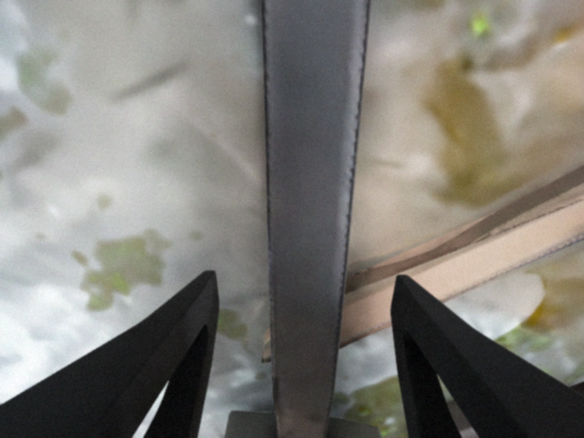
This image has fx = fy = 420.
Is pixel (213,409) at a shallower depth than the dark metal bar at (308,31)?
no
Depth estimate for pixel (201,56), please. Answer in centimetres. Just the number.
12.8
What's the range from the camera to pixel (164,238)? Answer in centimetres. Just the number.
16.7
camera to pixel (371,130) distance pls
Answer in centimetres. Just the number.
14.0
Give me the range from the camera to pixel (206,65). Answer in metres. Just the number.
0.130
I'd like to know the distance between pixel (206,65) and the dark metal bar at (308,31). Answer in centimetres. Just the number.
4.0
